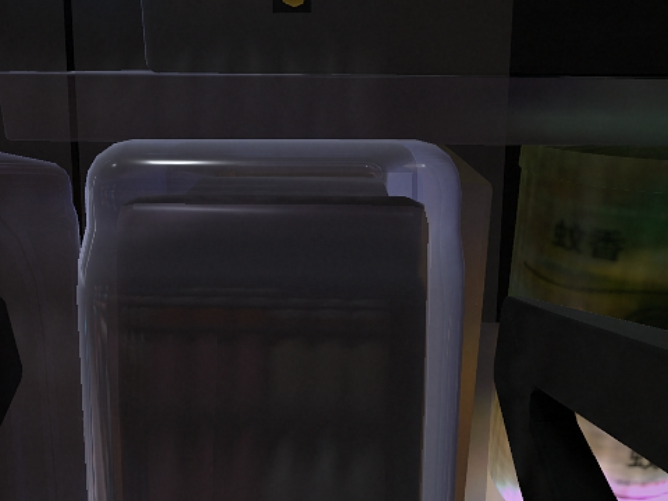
How far does point <636, 313> lie from the point of view of this shot (centimeters)?
Answer:
Roughly 27.2 centimetres.
How far does point <543, 430> lie from the point of view of this shot (centimeters)?
Answer:
Roughly 7.0 centimetres.
How far does point <603, 308> lie from the point of view of this shot (centimeters)?
Answer:
Roughly 27.8 centimetres.
How far does point <599, 71> lie from the point of view of this shot (centimeters)?
Answer:
Roughly 23.3 centimetres.
How far does point <522, 41> lie from the point of view of this shot (centimeters)?
Answer:
Roughly 22.8 centimetres.
How far does point <560, 210> lie from the point of view of this shot (centimeters)?
Answer:
Roughly 28.4 centimetres.
